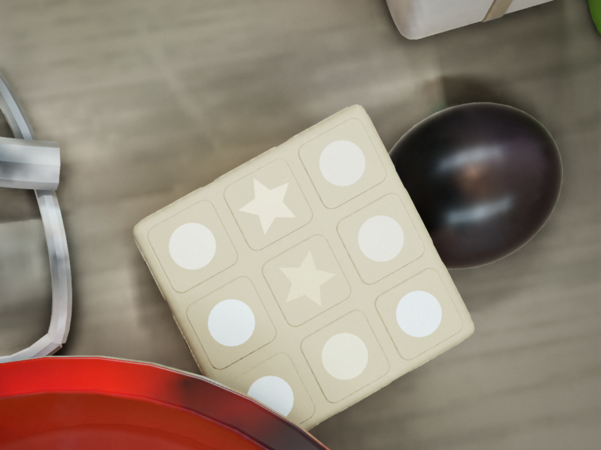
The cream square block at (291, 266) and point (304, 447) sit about 4.2 cm from each other.
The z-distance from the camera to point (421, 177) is 24.4 cm.
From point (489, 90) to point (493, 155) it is 3.8 cm.
